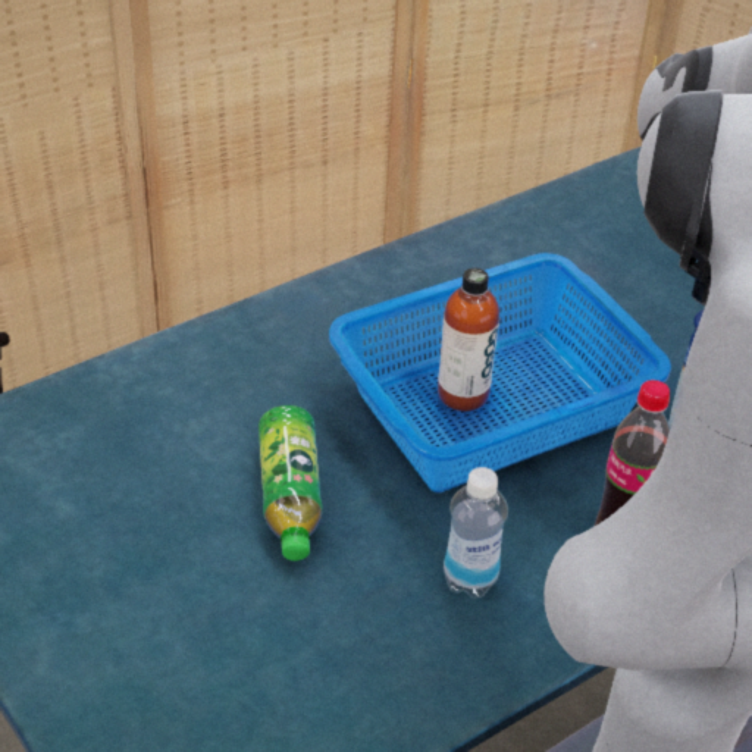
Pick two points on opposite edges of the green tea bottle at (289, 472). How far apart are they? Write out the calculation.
True size ~ 6.5 cm
Opposite edges: (261, 474), (318, 471)
Apparent size = sqrt((318 - 261)**2 + (474 - 471)**2) = 57 px
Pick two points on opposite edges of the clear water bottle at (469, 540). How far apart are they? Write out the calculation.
True size ~ 5.4 cm
Opposite edges: (449, 538), (500, 545)
Apparent size = sqrt((500 - 449)**2 + (545 - 538)**2) = 51 px
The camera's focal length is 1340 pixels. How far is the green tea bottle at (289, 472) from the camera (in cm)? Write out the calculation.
Depth = focal length * true size / apparent size = 1340 * 6.5 / 57 = 152.8 cm
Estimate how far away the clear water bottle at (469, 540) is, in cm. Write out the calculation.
Depth = focal length * true size / apparent size = 1340 * 5.4 / 51 = 141.9 cm
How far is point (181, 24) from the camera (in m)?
2.209
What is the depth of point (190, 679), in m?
1.374
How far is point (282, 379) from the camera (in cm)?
171.2
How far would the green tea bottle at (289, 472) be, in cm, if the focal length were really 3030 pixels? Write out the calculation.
Depth = focal length * true size / apparent size = 3030 * 6.5 / 57 = 345.5 cm
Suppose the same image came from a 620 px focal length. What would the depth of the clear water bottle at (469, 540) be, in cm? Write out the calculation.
Depth = focal length * true size / apparent size = 620 * 5.4 / 51 = 65.6 cm
